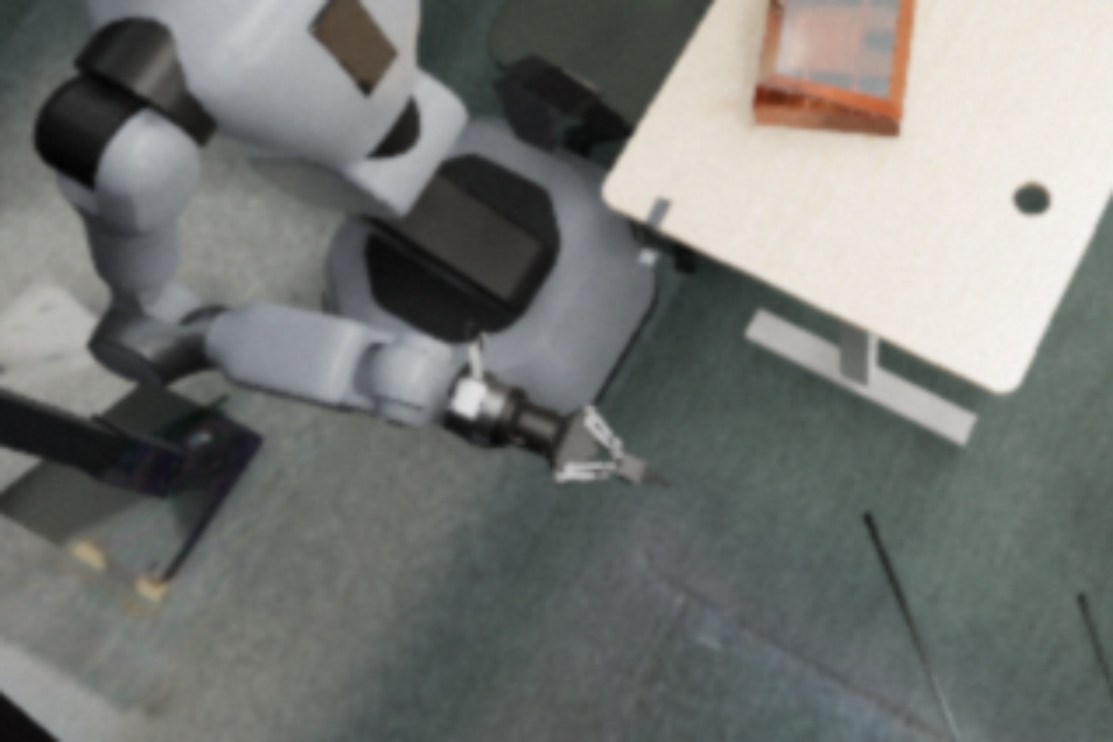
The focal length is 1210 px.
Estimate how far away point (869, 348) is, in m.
1.908
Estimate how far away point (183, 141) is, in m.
1.124
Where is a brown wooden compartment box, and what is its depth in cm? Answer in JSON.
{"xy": [848, 85], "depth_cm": 154.5}
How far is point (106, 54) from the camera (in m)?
1.086
